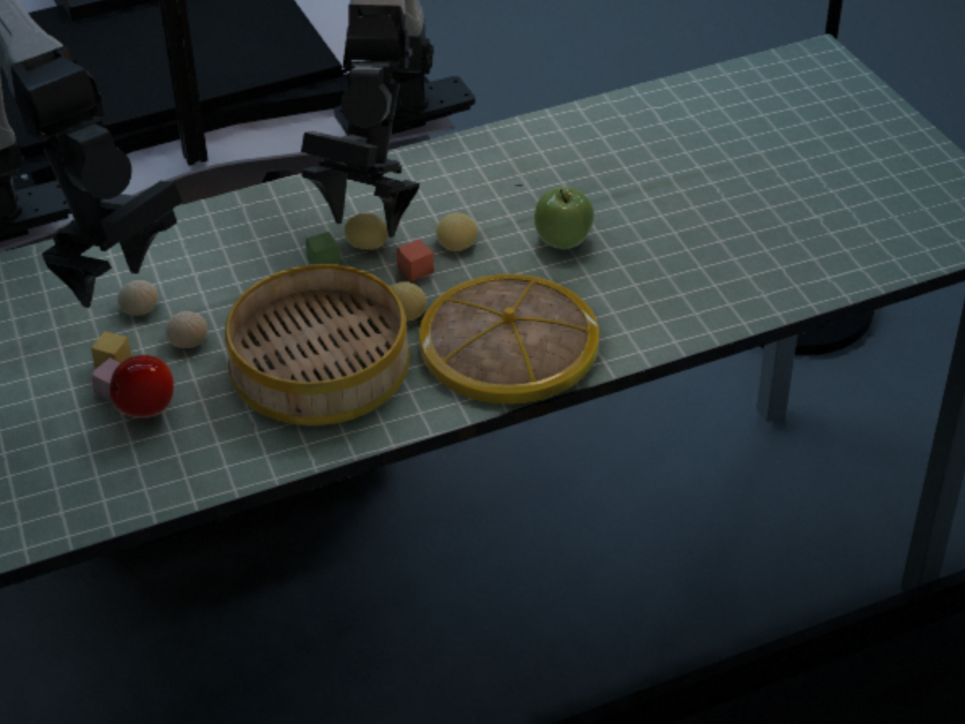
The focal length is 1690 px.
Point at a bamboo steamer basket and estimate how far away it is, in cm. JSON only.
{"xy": [368, 302], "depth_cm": 212.8}
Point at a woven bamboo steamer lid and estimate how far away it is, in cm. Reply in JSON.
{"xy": [504, 334], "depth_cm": 204.7}
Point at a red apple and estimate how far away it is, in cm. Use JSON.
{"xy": [136, 391], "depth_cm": 195.3}
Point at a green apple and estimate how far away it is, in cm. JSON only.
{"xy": [564, 216], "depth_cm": 217.6}
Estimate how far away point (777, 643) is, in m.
2.55
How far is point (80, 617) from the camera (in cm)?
272.5
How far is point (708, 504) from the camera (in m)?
2.87
